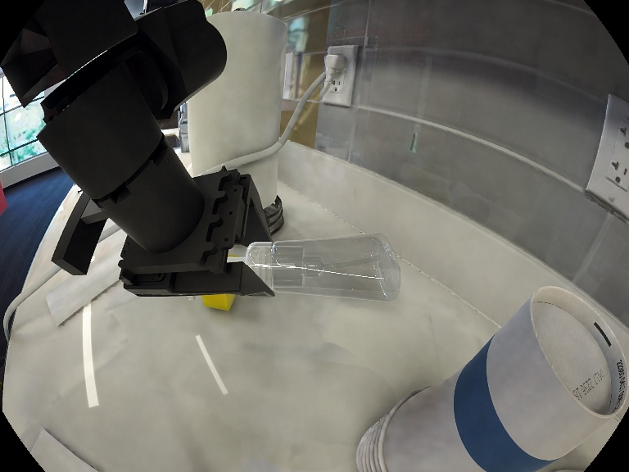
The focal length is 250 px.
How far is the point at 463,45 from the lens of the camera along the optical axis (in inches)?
8.01

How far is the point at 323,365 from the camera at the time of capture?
21.2 cm

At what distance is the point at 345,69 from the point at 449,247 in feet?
1.098

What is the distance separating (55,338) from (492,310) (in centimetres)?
56.5

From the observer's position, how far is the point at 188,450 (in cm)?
12.3

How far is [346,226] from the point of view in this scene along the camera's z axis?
44.4cm

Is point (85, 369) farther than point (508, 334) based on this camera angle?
Yes

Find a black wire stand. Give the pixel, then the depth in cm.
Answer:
(278, 203), 45.0 cm

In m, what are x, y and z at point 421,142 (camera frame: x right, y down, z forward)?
(0.149, -0.130, 0.306)

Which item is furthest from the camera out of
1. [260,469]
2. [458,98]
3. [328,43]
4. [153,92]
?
[328,43]

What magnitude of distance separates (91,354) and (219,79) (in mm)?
349

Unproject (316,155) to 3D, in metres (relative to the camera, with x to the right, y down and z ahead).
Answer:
(0.004, -0.163, 0.481)

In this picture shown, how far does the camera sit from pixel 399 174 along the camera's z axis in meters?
0.352

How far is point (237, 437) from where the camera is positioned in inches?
5.60

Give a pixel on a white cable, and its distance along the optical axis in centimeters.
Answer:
(334, 63), 34.0 centimeters

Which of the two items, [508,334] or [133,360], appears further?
[133,360]

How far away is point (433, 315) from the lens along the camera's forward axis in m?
0.276

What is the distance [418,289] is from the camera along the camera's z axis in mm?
316

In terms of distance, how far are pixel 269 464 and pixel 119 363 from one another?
17.1 cm

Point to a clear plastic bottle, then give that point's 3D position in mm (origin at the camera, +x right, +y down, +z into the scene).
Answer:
(356,277), at (35, 34, 199)
